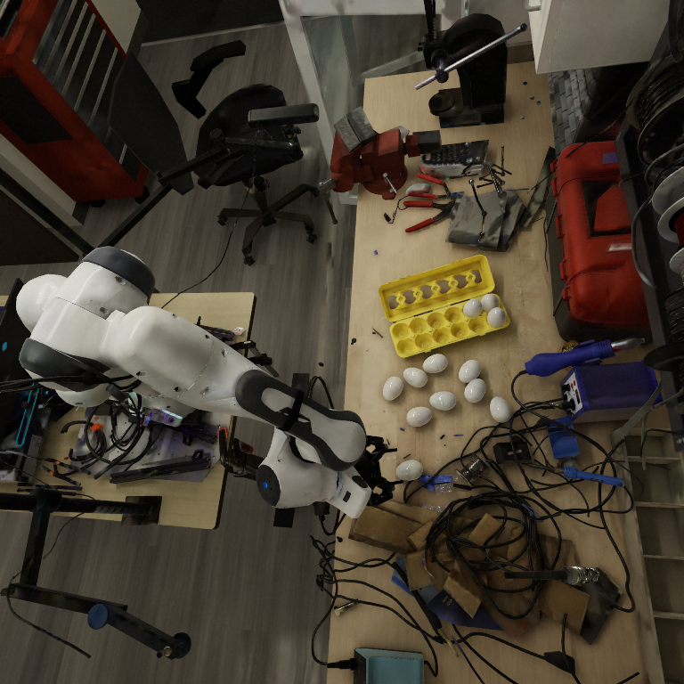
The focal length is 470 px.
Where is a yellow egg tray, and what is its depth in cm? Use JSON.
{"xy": [442, 332], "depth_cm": 120.9}
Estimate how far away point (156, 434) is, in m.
1.28
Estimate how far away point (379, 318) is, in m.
1.27
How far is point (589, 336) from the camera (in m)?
1.07
